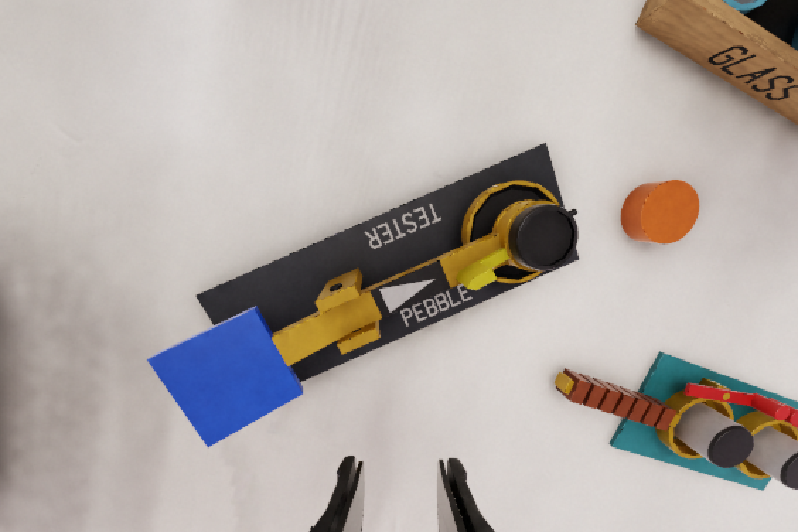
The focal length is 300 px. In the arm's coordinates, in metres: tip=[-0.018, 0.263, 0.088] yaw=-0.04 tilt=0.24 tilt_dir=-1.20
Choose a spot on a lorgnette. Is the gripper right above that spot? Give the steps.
Lorgnette: at (753, 423)
Spot straight below the gripper: (384, 358)
Error right in the picture ≈ 0.259 m
Error up in the picture ≈ -0.057 m
Picture right, in the arm's axes = (cos(yaw), sin(yaw)) = (cos(-0.04), sin(-0.04)) = (0.999, -0.040)
Picture up, in the arm's axes = (-sin(yaw), cos(yaw)) = (0.040, 0.999)
Move = error right × picture right + error up × picture up = 0.259 × (0.999, -0.040) + (-0.057) × (0.040, 0.999) = (0.256, -0.067) m
Target = tip + move = (-0.018, 0.263) + (0.256, -0.067) = (0.238, 0.196) m
Length of the move = √(0.256² + (-0.067)²) = 0.265 m
Lined up (within 0.02 m)? 0.265 ≥ 0.02, so no
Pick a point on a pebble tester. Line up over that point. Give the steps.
Pebble tester: at (255, 340)
Spot straight below the gripper: (384, 358)
Error right in the picture ≈ -0.053 m
Error up in the picture ≈ 0.040 m
Picture right, in the arm's axes = (cos(yaw), sin(yaw)) = (cos(-0.04), sin(-0.04)) = (0.999, -0.040)
Picture up, in the arm's axes = (-sin(yaw), cos(yaw)) = (0.040, 0.999)
Move = error right × picture right + error up × picture up = -0.053 × (0.999, -0.040) + 0.040 × (0.040, 0.999) = (-0.051, 0.042) m
Target = tip + move = (-0.018, 0.263) + (-0.051, 0.042) = (-0.069, 0.305) m
Length of the move = √((-0.051)² + 0.042²) = 0.066 m
Lined up already (within 0.02 m)? 0.066 ≥ 0.02, so no
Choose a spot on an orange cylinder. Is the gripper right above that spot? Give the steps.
Orange cylinder: at (645, 222)
Spot straight below the gripper: (384, 358)
Error right in the picture ≈ 0.149 m
Error up in the picture ≈ 0.083 m
Picture right, in the arm's axes = (cos(yaw), sin(yaw)) = (cos(-0.04), sin(-0.04)) = (0.999, -0.040)
Picture up, in the arm's axes = (-sin(yaw), cos(yaw)) = (0.040, 0.999)
Move = error right × picture right + error up × picture up = 0.149 × (0.999, -0.040) + 0.083 × (0.040, 0.999) = (0.152, 0.077) m
Target = tip + move = (-0.018, 0.263) + (0.152, 0.077) = (0.134, 0.340) m
Length of the move = √(0.152² + 0.077²) = 0.170 m
Lined up (within 0.02 m)? 0.170 ≥ 0.02, so no
